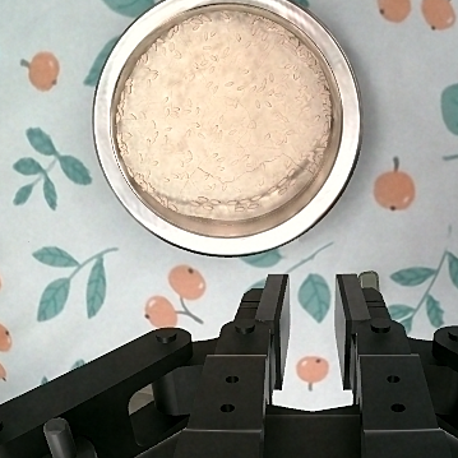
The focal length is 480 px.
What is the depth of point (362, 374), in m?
0.09
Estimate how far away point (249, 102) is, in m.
0.24
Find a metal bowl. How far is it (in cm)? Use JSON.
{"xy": [251, 237], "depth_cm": 24.1}
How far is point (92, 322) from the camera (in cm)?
29.6
